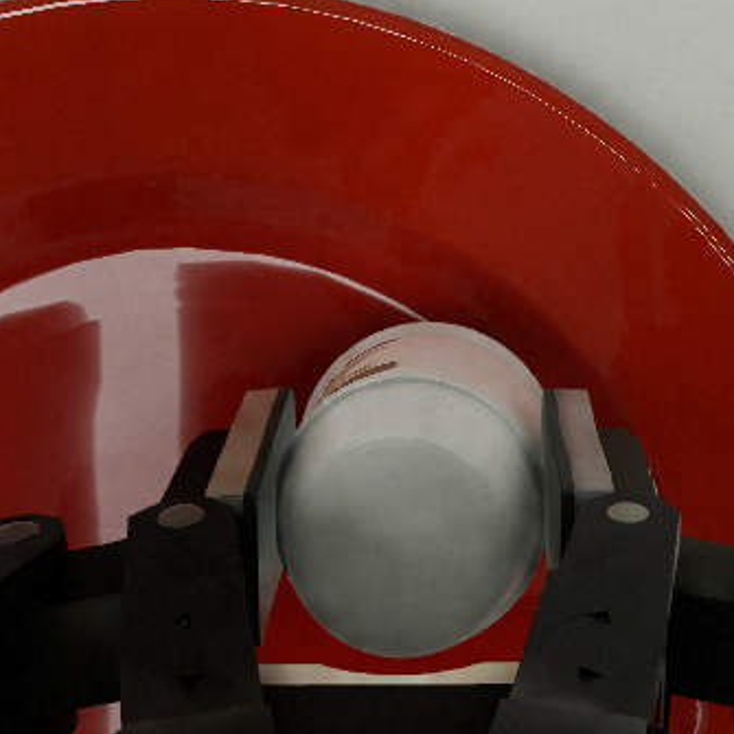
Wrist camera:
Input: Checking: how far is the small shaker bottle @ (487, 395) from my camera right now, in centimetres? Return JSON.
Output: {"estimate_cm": 18}
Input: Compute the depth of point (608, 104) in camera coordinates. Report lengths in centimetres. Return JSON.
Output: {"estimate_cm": 24}
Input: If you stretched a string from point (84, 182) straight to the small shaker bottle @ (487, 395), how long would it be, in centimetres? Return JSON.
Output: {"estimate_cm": 10}
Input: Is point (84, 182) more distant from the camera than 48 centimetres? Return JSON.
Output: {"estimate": false}
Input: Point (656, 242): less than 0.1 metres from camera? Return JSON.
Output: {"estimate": false}
